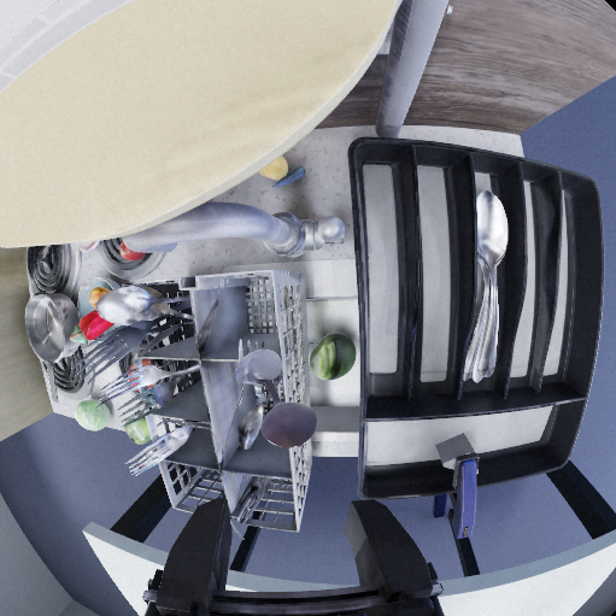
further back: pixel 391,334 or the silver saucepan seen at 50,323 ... The silver saucepan seen at 50,323
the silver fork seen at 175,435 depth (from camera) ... 10.7 inches
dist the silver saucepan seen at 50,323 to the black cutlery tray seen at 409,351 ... 20.9 inches
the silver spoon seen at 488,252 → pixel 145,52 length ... 13.1 inches
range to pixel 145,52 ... 3.6 inches
